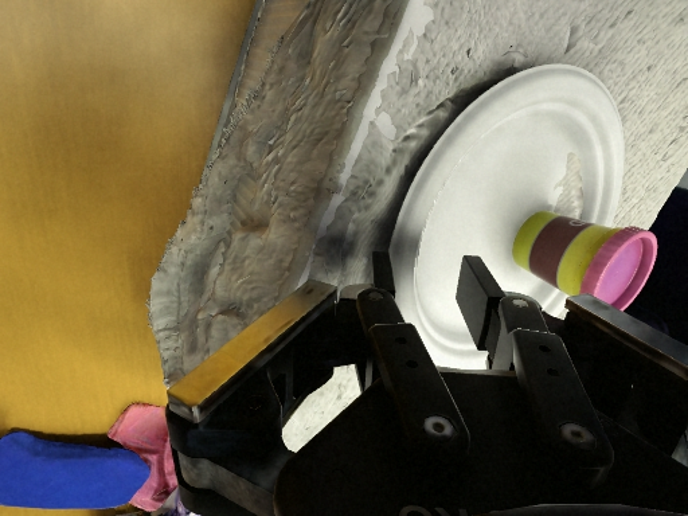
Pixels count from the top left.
**Pick the farther one: the box near (344, 151) or the blue cloth near (117, 477).**
The blue cloth.

**What's the camera depth reading for the play dough tub near (547, 247)?**
8.7 inches.

**Could you estimate how much farther the point at (366, 257) is from the camera than the point at (325, 367)?**
2.5 inches.

**What's the distance from my viewpoint to the point at (466, 437)?**
2.9 inches.

**For the log: distance between the play dough tub near (547, 247) and the point at (325, 367)?**
6.1 inches.

**What depth does the camera see the point at (312, 266) at?**
6.8 inches.

**Depth reading at the point at (194, 444)?**
3.1 inches.

